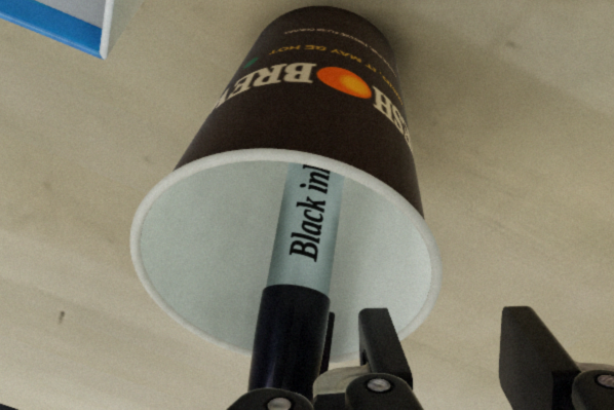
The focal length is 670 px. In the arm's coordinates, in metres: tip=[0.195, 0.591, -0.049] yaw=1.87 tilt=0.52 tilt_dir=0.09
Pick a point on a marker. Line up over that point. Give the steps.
Marker: at (316, 212)
Spot straight below the gripper: (440, 275)
Error right in the image ≈ -0.037 m
Error up in the image ≈ -0.012 m (measured in the arm's xy plane; from this camera angle, the point appears above the landing spot)
Image right, in the arm's axes = (cos(yaw), sin(yaw)) = (cos(1.87), sin(1.87)) = (-0.295, 0.956)
Image up, in the arm's axes = (-sin(yaw), cos(yaw)) = (-0.956, -0.295)
Move = error right * image right + error up * image up = -0.037 * (-0.295, 0.956) + (-0.012) * (-0.956, -0.295) = (0.022, -0.032) m
Target = tip + move = (0.195, 0.591) + (0.022, -0.032) = (0.217, 0.559) m
Distance to move = sqrt(0.022^2 + (-0.032)^2) = 0.039 m
Lined up already (within 0.02 m)? 0.039 >= 0.02, so no
